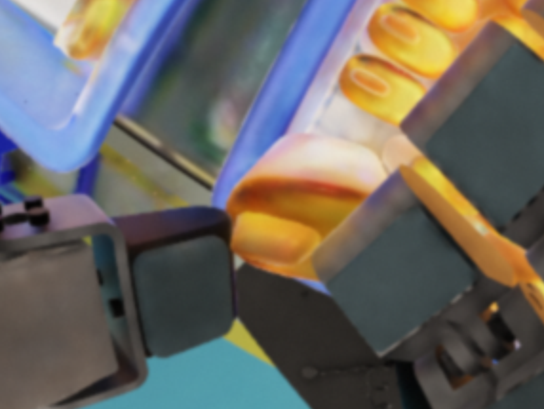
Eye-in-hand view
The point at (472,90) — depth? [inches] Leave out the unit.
2.2
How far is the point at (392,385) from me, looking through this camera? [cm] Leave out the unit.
77.7
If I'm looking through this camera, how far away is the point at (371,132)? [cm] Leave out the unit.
24.5
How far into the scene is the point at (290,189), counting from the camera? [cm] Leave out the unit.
9.0
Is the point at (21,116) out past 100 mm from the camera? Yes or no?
yes
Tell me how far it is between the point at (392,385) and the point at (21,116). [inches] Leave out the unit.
31.4
